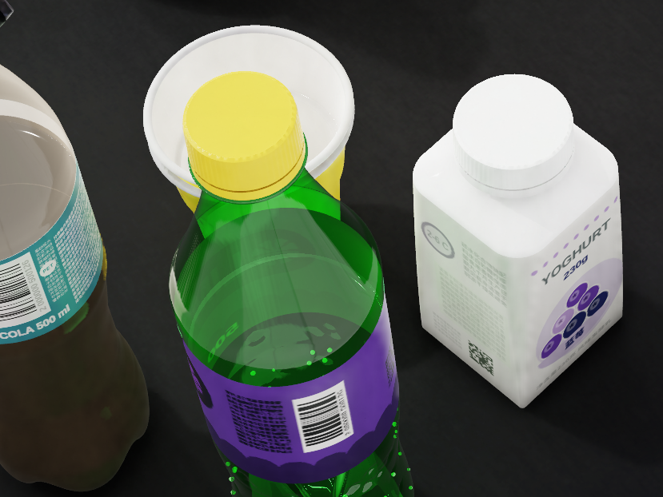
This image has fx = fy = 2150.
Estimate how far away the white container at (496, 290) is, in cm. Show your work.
Physical span ~ 7.1 cm
Opposite edges: (415, 245), (621, 236)
Span in the image = sqrt((621 - 415)**2 + (245 - 236)**2) = 206 px
Distance = focal length * physical span / span in the image = 2150 * 7.1 / 206 = 74.1 cm
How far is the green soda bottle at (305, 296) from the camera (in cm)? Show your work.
Physical span ~ 6.0 cm
Opposite edges: (174, 315), (383, 285)
Span in the image = sqrt((383 - 174)**2 + (315 - 285)**2) = 211 px
Distance = focal length * physical span / span in the image = 2150 * 6.0 / 211 = 61.1 cm
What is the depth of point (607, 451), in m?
0.77
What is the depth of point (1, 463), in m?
0.76
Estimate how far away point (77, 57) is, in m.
0.89
